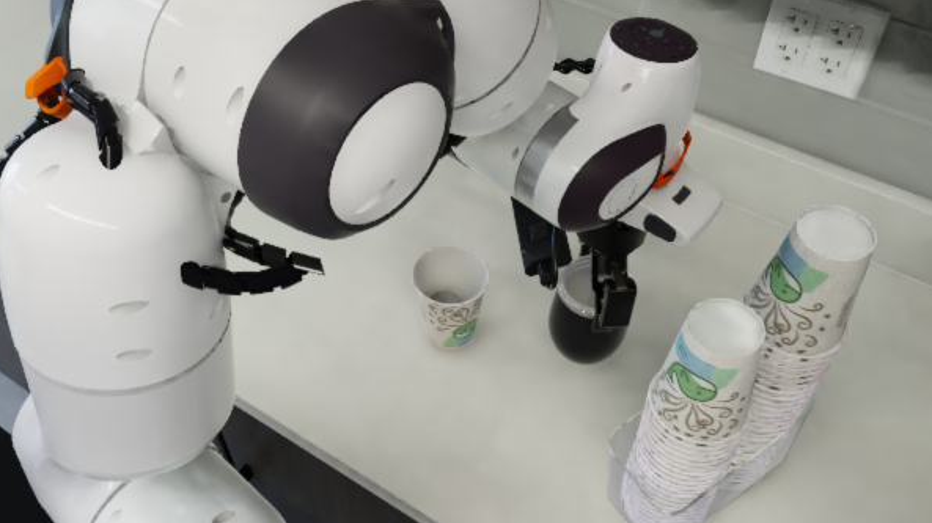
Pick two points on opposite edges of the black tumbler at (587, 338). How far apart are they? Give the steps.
Actual span ~ 8.2 cm
Opposite edges: (548, 315), (614, 353)
Span in the image = sqrt((614 - 548)**2 + (353 - 315)**2) = 76 px
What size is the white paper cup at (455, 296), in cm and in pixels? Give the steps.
Actual span ~ 12.7 cm
Opposite edges: (442, 245), (468, 345)
Span in the image = sqrt((468 - 442)**2 + (345 - 245)**2) = 103 px
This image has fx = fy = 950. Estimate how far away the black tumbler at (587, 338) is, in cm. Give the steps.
Depth = focal length * actual span / span in the image = 950 * 8.2 / 76 = 102.5 cm
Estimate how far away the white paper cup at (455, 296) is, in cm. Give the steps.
Depth = focal length * actual span / span in the image = 950 * 12.7 / 103 = 117.1 cm
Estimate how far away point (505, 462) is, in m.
1.049
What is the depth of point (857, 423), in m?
1.044
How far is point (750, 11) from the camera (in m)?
1.062
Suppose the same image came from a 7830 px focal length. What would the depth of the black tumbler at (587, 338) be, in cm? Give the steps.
Depth = focal length * actual span / span in the image = 7830 * 8.2 / 76 = 844.8 cm
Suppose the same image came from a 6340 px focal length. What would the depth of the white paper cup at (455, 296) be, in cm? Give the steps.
Depth = focal length * actual span / span in the image = 6340 * 12.7 / 103 = 781.7 cm
